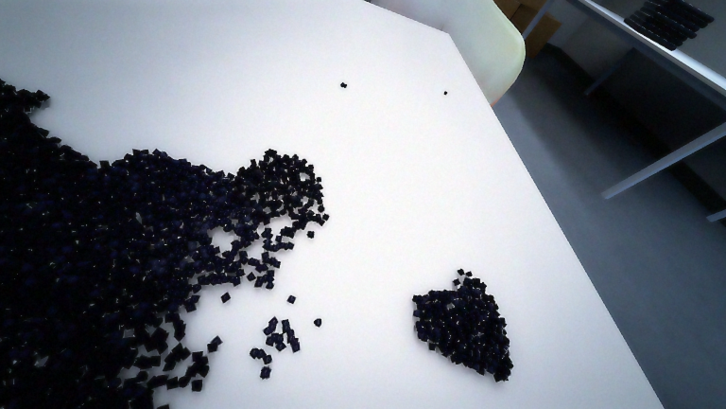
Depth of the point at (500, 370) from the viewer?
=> 7.8 cm
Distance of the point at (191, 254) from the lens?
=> 6.8 cm
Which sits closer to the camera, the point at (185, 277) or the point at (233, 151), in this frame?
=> the point at (185, 277)
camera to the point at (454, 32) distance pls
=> 29.7 cm
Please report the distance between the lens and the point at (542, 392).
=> 8.0 cm
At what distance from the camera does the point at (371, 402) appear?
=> 6.4 cm
